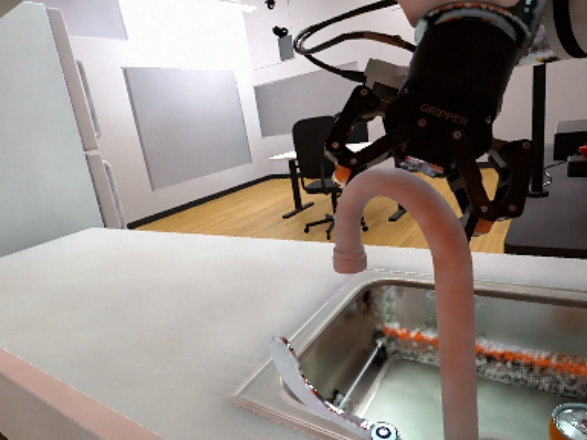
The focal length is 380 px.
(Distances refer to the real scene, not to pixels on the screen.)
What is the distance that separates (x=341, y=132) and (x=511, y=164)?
126 millimetres

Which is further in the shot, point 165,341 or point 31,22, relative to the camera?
point 31,22

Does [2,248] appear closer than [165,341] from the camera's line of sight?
No

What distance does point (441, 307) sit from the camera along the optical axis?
0.641 ft

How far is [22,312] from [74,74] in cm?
101.8

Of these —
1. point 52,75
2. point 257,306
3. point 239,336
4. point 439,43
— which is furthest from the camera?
point 52,75

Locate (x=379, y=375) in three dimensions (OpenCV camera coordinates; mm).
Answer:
(129, 233, 578)

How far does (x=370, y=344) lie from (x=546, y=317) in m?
0.245

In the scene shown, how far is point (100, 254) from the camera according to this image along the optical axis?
40.77 inches

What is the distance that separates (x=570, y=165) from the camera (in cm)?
105.9

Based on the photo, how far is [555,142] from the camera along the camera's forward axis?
1271 mm

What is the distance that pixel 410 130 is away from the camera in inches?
11.29

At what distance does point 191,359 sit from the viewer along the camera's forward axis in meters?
0.488

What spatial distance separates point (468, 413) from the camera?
206 mm

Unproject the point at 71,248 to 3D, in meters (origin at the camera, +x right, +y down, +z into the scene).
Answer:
(-0.687, 0.088, 1.150)

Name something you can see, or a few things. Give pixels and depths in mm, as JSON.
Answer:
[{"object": "faucet spout", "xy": [448, 309], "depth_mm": 192}, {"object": "faucet handle", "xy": [303, 385], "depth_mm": 302}]

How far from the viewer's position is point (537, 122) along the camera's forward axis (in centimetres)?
89.9

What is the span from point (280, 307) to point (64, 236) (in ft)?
3.698
